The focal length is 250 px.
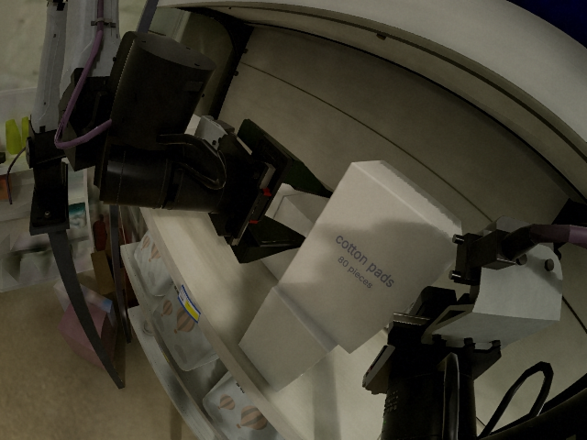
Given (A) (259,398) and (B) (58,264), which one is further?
(B) (58,264)

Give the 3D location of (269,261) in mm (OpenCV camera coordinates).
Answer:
(-46, 78, 470)

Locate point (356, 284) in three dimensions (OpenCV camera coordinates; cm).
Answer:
(5.2, 5.4, 20.1)

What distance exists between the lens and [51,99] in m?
0.213

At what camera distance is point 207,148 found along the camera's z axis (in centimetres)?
12.3

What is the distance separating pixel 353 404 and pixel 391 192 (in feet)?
1.093

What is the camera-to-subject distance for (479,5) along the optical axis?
7.8cm

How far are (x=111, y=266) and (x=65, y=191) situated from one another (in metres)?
1.465

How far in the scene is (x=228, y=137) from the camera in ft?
0.726

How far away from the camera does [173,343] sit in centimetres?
58.1

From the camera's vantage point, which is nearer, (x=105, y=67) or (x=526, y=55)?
(x=526, y=55)

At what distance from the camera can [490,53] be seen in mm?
85

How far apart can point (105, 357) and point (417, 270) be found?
3.851 feet

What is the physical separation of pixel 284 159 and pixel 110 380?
170.2 cm

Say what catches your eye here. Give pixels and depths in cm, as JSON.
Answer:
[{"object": "white box", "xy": [379, 263], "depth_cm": 18.5}]

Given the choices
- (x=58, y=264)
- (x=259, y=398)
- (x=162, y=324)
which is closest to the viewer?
(x=259, y=398)

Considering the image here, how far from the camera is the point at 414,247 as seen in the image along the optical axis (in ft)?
0.546

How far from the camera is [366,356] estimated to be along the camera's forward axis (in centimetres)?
39.5
